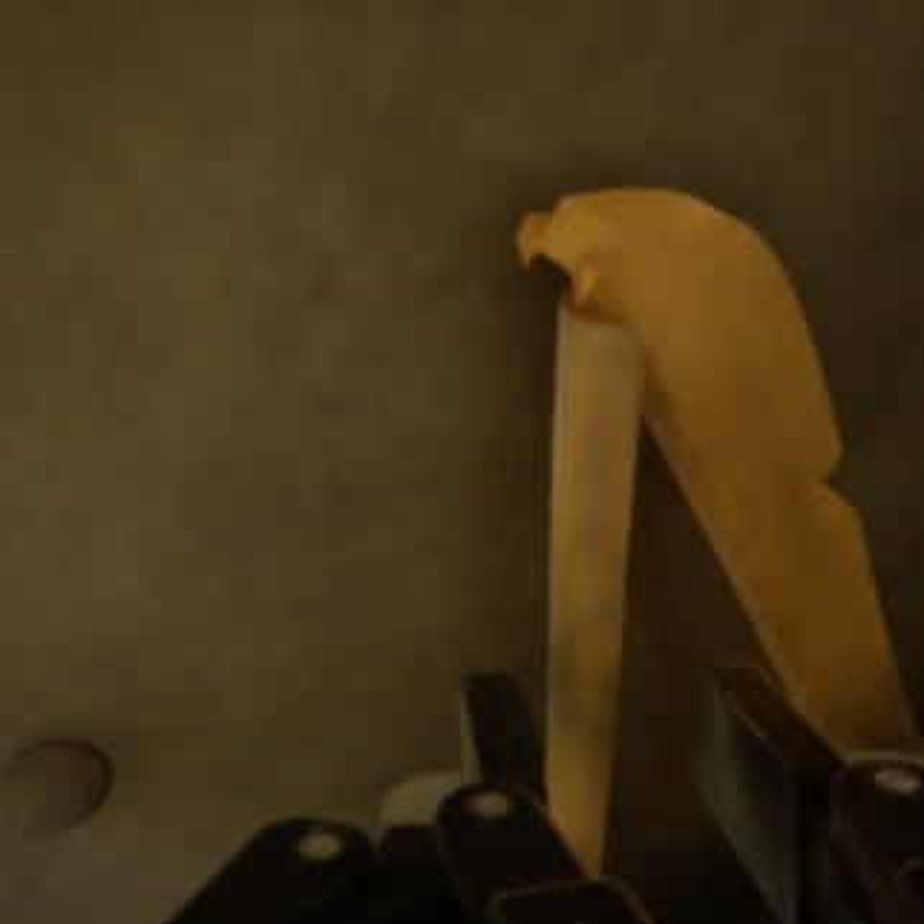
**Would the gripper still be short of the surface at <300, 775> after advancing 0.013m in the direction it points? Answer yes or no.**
Yes

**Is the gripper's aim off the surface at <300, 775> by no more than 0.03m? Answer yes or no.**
No

